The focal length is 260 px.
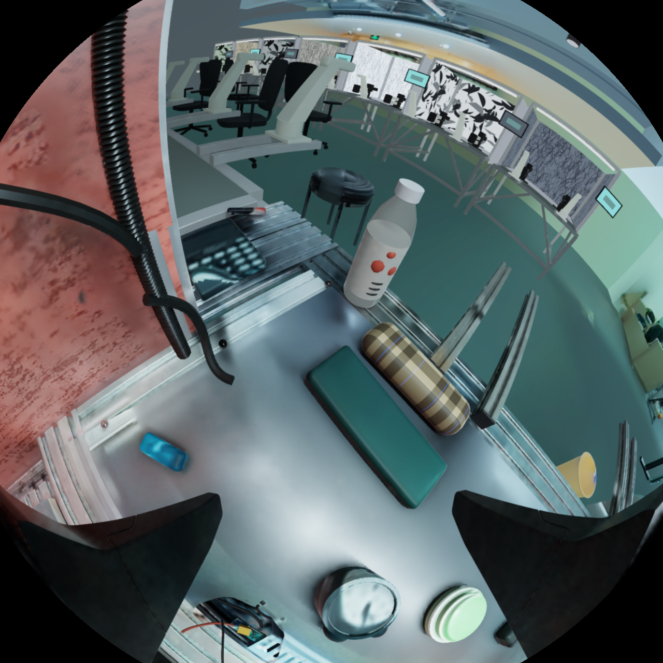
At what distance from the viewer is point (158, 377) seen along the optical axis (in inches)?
10.49

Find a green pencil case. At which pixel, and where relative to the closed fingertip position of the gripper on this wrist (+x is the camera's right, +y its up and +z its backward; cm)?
(339, 373), offset (0.6, 1.7, -22.1)

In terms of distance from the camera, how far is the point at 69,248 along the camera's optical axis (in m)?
0.12

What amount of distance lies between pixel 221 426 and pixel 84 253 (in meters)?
0.21

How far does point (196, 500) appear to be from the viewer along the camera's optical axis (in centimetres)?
6.6

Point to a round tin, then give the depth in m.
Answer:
[443, 607], 0.158 m

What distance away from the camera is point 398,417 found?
0.929 feet

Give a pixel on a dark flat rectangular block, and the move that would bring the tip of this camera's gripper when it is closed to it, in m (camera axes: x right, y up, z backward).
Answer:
(219, 255), offset (-0.175, 0.183, -0.292)

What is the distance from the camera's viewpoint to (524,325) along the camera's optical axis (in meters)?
0.45

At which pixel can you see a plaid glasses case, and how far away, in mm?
[411,371], 301 mm

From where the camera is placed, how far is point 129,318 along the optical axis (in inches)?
8.26

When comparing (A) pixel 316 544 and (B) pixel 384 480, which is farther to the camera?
(B) pixel 384 480

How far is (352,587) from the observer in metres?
0.15

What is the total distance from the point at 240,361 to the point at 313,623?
320 millimetres

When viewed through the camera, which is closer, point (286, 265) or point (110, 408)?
point (110, 408)

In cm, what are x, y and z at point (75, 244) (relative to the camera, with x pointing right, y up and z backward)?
(-18.5, 6.3, -11.7)

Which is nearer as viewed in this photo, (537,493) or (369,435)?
(369,435)

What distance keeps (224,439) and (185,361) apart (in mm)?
109

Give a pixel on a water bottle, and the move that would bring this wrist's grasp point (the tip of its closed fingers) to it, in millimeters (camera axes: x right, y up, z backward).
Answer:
(401, 216), offset (75, 194, -191)

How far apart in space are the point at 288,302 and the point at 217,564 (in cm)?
34.2

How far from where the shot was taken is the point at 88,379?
205 mm

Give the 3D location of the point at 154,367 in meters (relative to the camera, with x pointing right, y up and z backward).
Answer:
(-0.224, -0.046, -0.278)

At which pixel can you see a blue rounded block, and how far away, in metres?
(176,462), 0.205 metres
